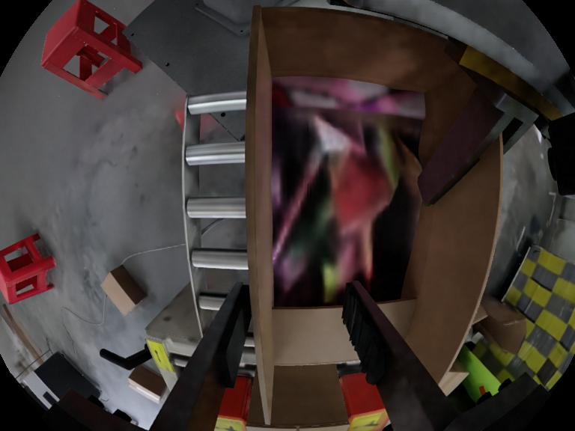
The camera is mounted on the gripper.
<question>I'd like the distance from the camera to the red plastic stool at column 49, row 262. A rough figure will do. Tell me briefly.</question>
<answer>82 cm or so.</answer>
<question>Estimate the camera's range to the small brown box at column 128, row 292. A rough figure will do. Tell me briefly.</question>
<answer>Around 79 cm.</answer>
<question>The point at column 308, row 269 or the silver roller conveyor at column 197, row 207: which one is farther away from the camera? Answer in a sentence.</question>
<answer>The silver roller conveyor at column 197, row 207 is further.</answer>
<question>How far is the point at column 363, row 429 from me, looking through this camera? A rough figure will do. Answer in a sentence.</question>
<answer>The point at column 363, row 429 sits about 21 cm away.</answer>
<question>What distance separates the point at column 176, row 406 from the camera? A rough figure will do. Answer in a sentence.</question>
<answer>It's 3 cm away.</answer>
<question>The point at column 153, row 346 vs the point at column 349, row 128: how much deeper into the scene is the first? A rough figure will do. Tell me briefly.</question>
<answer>Looks like 17 cm.</answer>
